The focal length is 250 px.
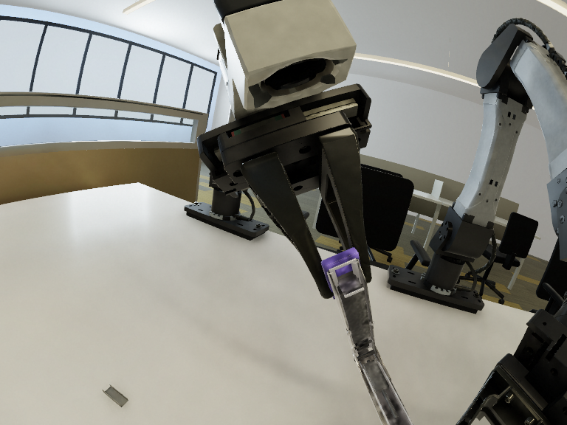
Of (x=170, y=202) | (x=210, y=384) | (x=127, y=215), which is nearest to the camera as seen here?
(x=210, y=384)

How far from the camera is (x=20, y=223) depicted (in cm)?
29.7

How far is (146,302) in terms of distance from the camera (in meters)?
0.251

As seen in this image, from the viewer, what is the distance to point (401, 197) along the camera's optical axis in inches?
44.05

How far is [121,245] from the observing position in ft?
1.161

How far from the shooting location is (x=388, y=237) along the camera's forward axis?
117.7 centimetres

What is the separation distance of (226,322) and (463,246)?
352 mm

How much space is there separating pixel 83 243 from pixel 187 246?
0.628 feet

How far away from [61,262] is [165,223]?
240 mm

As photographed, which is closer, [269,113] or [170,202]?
[269,113]

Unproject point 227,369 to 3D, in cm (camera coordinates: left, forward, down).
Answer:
(5.2, 19.3, 14.4)

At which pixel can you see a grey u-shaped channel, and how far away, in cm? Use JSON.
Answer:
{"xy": [117, 397], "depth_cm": 12.7}

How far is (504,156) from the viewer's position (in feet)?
0.810

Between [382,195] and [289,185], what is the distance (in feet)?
3.729

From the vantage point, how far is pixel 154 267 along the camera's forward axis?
1.061ft

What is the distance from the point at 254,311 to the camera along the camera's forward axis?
11.28 inches

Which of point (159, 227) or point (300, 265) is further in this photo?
point (159, 227)

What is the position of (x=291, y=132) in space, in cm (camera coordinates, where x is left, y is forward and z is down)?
(-0.4, 11.8, -3.9)
